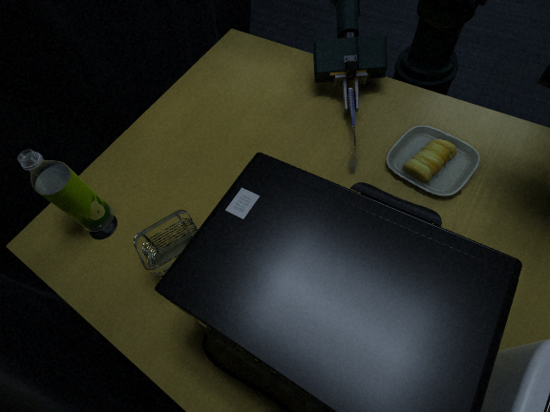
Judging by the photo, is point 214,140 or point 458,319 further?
point 214,140

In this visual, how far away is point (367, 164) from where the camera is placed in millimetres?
694

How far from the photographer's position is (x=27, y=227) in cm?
69.9

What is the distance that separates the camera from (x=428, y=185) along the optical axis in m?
0.653

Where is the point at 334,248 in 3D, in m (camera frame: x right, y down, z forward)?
(0.070, 0.050, 0.400)

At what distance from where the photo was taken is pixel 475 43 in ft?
6.310

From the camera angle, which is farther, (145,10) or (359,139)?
(145,10)

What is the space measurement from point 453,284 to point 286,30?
216.8 centimetres

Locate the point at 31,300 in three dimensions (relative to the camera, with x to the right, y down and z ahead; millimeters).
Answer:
(-778, 304, 1051)

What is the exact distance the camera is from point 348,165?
0.697 metres

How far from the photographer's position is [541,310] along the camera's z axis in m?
0.531

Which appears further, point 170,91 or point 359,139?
point 170,91

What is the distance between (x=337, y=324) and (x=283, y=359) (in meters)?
0.066

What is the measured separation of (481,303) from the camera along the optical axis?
35.5 cm

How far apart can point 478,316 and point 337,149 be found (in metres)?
0.443

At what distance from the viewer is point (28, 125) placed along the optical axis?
1035mm

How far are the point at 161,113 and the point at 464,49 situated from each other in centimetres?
182.5
